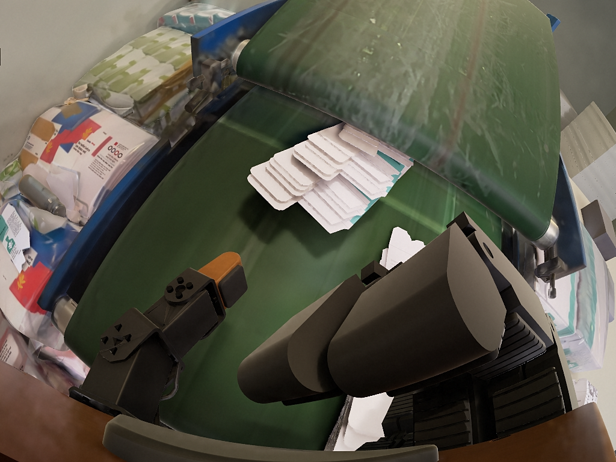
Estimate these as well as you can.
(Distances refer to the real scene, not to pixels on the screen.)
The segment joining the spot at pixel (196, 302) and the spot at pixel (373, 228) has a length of 21 centimeters.
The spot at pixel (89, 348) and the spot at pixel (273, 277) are 20 centimeters apart.
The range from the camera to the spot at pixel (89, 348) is 17 centimeters.
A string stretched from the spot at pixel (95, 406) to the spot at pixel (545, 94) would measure 61 centimeters.
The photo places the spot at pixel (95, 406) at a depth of 8 centimeters.
